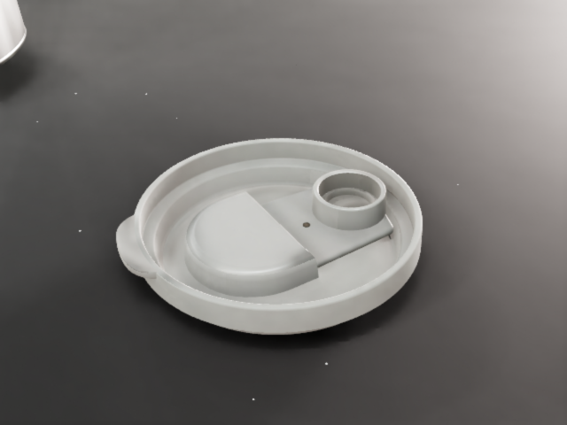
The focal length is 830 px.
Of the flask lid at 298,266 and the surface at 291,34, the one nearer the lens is the flask lid at 298,266.
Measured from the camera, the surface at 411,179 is 31.0 cm away.
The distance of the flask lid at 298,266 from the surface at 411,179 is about 9.0 cm.
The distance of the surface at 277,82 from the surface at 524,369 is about 19.2 cm.
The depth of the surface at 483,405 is 21.5 cm.
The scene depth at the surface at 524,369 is 22.7 cm.
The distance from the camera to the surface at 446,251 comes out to 27.2 cm.
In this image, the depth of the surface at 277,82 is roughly 37.5 cm.
